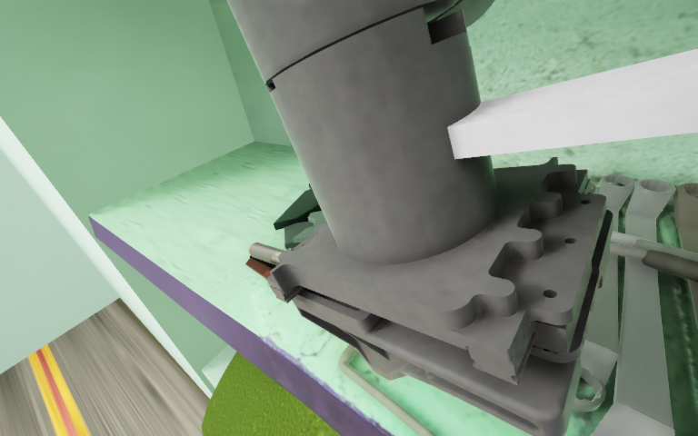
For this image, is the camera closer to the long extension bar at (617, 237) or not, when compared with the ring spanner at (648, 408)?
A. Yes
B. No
B.

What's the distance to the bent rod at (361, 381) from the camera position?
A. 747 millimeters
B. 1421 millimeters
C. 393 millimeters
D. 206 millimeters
D.

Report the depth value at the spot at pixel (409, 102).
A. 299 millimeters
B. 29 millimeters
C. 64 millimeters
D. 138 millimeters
C.

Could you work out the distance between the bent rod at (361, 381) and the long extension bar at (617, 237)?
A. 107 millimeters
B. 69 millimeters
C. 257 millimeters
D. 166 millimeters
C.

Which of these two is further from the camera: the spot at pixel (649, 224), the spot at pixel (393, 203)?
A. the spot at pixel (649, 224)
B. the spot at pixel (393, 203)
A.

